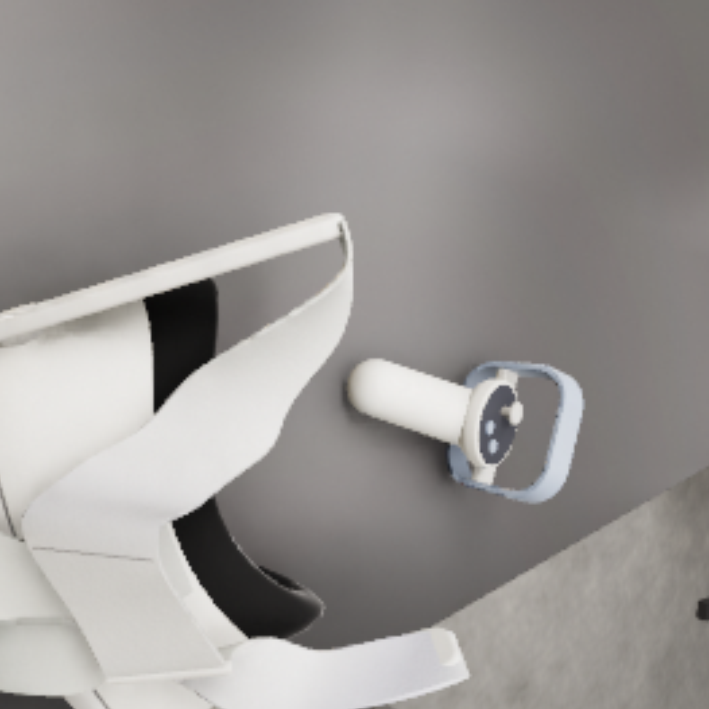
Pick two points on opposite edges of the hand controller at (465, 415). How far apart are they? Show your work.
True size ≈ 13.9 cm
Edge pixels: (347, 386), (574, 443)
Size in the image = √((574 − 347)² + (443 − 386)²) = 234 px
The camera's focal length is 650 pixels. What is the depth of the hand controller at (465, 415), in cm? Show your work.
Depth = focal length × true size ÷ size in the image = 650 × 13.9 ÷ 234 = 38.6 cm
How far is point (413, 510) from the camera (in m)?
0.432
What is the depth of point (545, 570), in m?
1.886
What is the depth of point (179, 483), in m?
0.221
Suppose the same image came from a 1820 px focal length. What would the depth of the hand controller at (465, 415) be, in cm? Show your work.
Depth = focal length × true size ÷ size in the image = 1820 × 13.9 ÷ 234 = 108.1 cm
